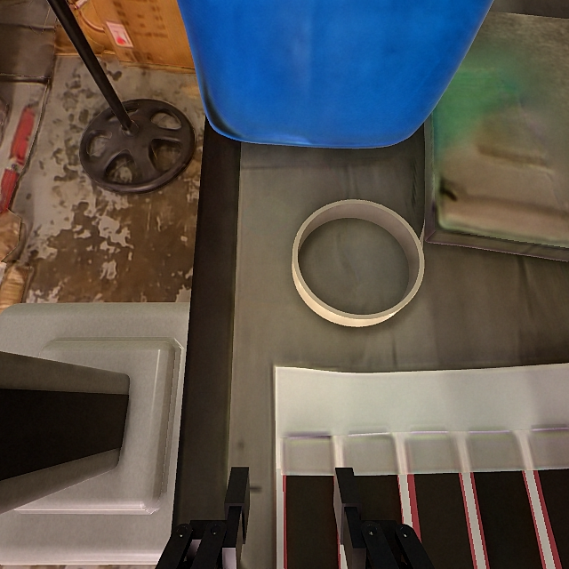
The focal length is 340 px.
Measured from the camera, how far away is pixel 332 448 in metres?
0.190

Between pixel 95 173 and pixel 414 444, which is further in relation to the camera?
pixel 95 173

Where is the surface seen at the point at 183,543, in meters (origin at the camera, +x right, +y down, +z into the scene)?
(-0.031, 0.079, 0.102)

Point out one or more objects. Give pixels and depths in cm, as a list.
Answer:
- cream masking tape roll (311,223): 22.8 cm
- white sheet (329,408): 19.8 cm
- stand fan (137,134): 120.0 cm

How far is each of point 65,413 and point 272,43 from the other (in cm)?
49.8

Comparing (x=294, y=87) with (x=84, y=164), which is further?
(x=84, y=164)

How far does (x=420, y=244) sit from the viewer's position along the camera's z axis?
21.8cm

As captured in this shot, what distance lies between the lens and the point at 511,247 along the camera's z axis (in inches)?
8.86

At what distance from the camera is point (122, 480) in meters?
0.594

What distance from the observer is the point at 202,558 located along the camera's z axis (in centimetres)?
9.8

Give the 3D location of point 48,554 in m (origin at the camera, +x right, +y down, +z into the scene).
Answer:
(-0.417, 0.477, 0.595)

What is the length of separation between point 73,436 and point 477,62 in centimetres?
62.6

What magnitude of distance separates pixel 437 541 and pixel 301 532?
0.071 metres

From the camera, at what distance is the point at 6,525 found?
606 mm

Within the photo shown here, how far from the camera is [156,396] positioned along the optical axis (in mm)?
642

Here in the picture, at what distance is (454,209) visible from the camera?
0.225 m

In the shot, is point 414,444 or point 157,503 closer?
point 414,444

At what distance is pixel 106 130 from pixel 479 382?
1.435m
